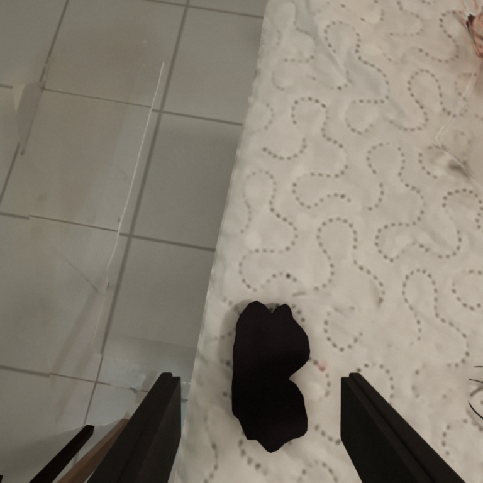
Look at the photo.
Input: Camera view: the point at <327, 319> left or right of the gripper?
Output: It's right for the point at <327, 319>.
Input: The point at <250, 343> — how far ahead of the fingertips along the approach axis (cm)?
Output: About 2cm, forward only.
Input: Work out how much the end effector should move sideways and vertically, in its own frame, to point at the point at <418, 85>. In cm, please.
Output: It's 9cm right and 14cm up.
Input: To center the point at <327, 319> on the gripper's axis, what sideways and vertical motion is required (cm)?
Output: The gripper should go 4cm right and 2cm up.
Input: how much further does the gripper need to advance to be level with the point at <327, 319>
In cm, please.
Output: Roughly 3cm.
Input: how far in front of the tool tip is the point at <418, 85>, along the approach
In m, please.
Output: Roughly 0.04m.
